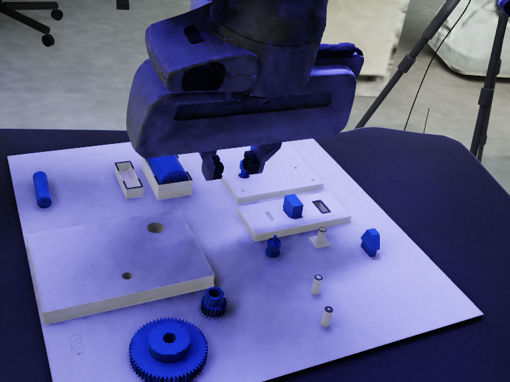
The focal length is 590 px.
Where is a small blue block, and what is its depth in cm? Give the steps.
Location: (372, 238)
Edge pixels: (370, 228), (370, 257)
Size in pixels = 257 - 228 = 29 px
True size: about 3.0 cm
Depth = focal length * true size / size in pixels = 590 * 3.0 / 29 = 61.0 cm
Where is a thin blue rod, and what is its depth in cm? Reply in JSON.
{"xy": [46, 199], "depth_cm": 60.9}
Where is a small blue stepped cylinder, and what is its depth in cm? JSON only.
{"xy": [271, 250], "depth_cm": 58.8}
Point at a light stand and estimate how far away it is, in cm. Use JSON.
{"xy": [478, 143], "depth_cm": 156.8}
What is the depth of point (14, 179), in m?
0.650
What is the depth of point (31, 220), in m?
0.596
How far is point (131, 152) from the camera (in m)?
0.723
